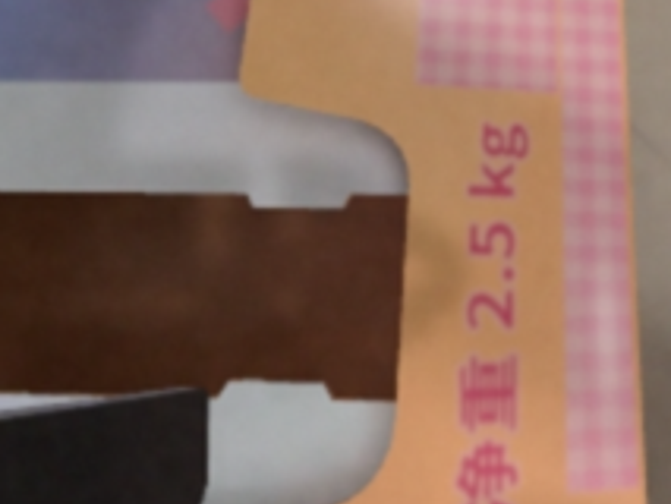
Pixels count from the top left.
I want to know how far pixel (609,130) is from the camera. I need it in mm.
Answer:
around 153 millimeters
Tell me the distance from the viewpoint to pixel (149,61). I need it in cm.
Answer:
around 21.7 centimeters
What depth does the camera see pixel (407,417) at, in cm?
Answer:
around 17.1 centimeters
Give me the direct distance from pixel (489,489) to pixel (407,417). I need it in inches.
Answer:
around 1.2 inches
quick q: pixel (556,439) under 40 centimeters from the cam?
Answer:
yes
